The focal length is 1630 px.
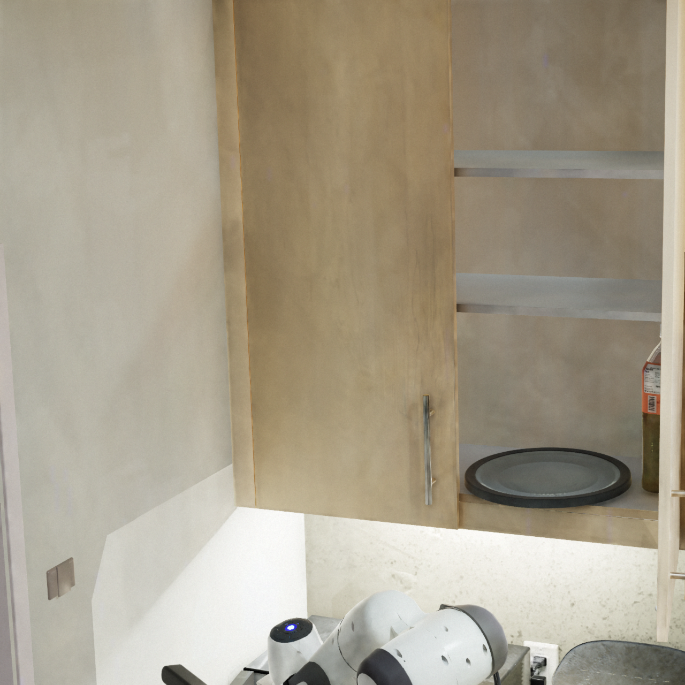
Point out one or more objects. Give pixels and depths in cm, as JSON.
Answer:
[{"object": "cabinet door", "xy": [671, 313], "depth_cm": 229.8}, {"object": "dark round dish", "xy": [523, 481], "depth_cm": 295.1}]

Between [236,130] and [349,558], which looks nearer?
[236,130]

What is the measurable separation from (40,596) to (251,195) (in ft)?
2.757

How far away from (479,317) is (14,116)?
112.2 cm

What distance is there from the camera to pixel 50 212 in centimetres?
249.4

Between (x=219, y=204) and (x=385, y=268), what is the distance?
1.111 ft

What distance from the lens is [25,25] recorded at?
7.889ft

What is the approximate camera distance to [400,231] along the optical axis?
9.373ft

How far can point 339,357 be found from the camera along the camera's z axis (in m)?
2.955

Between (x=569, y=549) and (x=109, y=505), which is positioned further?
(x=569, y=549)

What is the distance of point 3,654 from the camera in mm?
2492

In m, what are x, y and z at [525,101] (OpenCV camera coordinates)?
(0.342, -0.451, 3.054)

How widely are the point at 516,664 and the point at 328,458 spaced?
1.781 ft

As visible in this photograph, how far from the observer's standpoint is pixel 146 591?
2829 millimetres

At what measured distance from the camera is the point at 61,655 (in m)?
2.600

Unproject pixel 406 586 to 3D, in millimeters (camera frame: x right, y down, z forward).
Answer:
(132, 498, 3334)

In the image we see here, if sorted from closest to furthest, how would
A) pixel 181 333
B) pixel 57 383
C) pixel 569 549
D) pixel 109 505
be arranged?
pixel 57 383
pixel 109 505
pixel 181 333
pixel 569 549

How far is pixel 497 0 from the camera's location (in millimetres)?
3035
